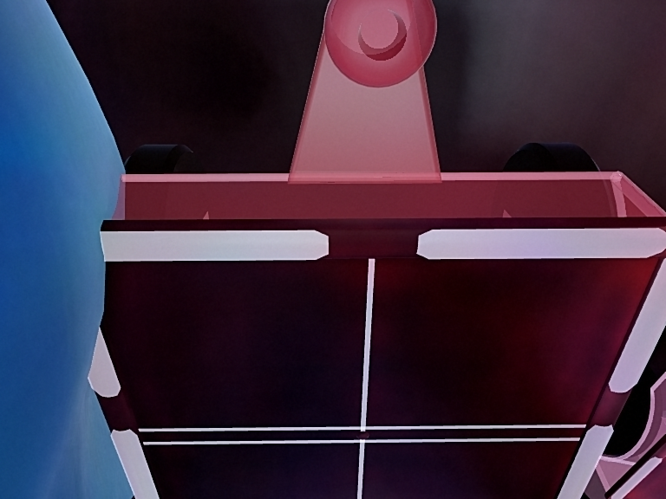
**how far away is the point at [248, 68] from the point at [190, 466]
Give it in millimeters. Reply in plain English.**
Estimated: 100 millimeters.

**Okay, the point at [190, 466] versus the point at [499, 262]: which one's closer to the camera? Reply in plain English.**
The point at [499, 262] sits closer.

**Depth-wise, which is further back, the point at [248, 68] or the point at [298, 339]? Reply in plain English.**
The point at [248, 68], it's more distant.

**Which one is closer up, the point at [476, 90] or the point at [310, 444]? Reply in plain English.**
The nearer one is the point at [310, 444].

**Tell me how far into the scene the point at [658, 102] sits, measured from the camera. Give it in millimeters. Reply in plain English.**
The camera is 140 millimeters from the point at [658, 102].

